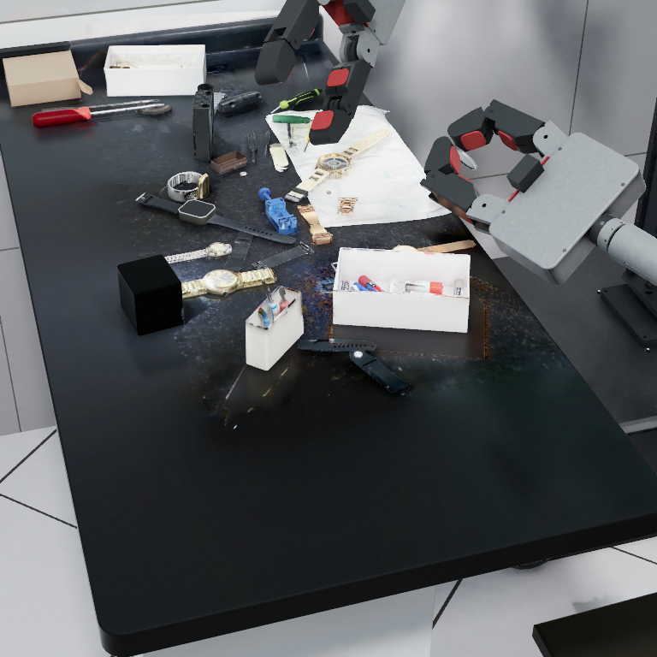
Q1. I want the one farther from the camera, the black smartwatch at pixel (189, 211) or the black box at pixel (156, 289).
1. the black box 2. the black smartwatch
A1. 2. the black smartwatch

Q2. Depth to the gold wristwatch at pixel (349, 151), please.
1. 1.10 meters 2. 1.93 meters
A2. 2. 1.93 meters

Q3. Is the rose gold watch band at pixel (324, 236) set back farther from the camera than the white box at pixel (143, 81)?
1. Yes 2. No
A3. 2. No

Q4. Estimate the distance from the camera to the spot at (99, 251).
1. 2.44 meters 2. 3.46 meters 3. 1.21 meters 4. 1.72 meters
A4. 4. 1.72 meters

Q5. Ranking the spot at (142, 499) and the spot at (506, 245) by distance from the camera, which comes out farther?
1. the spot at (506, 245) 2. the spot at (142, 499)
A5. 1. the spot at (506, 245)

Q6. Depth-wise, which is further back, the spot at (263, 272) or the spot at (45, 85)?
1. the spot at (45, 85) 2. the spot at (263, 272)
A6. 1. the spot at (45, 85)

